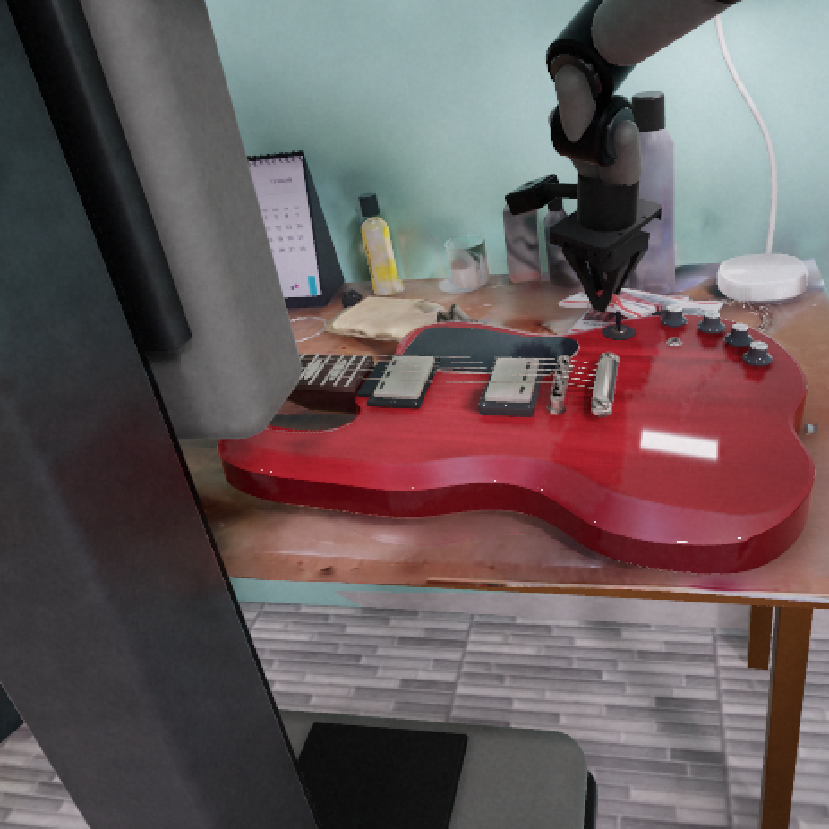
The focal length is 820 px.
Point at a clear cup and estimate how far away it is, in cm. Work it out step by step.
Pixel: (475, 255)
Opposite edges: (449, 264), (486, 259)
Apparent size = √((486 - 449)² + (264 - 259)²) = 37 px
Actual size ≈ 4.6 cm
Depth = focal length × actual size / apparent size = 820 × 4.6 / 37 = 101.9 cm
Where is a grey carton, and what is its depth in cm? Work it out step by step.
Pixel: (527, 256)
Opposite edges: (505, 244), (540, 241)
Apparent size = √((540 - 505)² + (244 - 241)²) = 35 px
Actual size ≈ 4.3 cm
Depth = focal length × actual size / apparent size = 820 × 4.3 / 35 = 100.7 cm
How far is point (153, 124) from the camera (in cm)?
42.7
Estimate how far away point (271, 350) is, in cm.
53.2
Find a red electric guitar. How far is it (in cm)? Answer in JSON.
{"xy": [720, 412], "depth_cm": 64.0}
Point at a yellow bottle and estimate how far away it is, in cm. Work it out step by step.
Pixel: (376, 265)
Opposite edges: (372, 218), (387, 295)
Apparent size = √((387 - 372)² + (295 - 218)²) = 78 px
Actual size ≈ 9.7 cm
Depth = focal length × actual size / apparent size = 820 × 9.7 / 78 = 102.0 cm
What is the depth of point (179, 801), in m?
0.51
